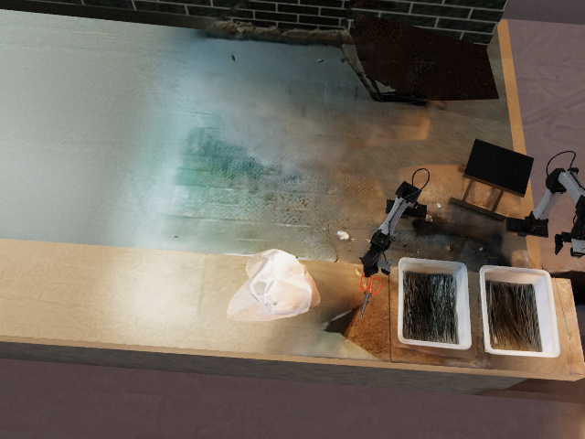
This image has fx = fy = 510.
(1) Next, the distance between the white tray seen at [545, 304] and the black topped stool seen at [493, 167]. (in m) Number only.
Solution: 0.70
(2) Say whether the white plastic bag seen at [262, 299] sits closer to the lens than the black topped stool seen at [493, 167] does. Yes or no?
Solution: yes
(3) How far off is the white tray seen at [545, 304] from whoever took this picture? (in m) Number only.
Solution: 2.35
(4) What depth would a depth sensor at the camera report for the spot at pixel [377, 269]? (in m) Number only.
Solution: 2.38
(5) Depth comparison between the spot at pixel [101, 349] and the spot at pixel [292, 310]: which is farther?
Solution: spot at pixel [101, 349]
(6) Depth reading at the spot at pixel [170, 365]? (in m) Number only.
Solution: 3.06
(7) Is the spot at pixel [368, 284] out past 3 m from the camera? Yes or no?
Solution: no
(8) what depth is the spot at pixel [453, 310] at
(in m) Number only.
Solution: 2.38
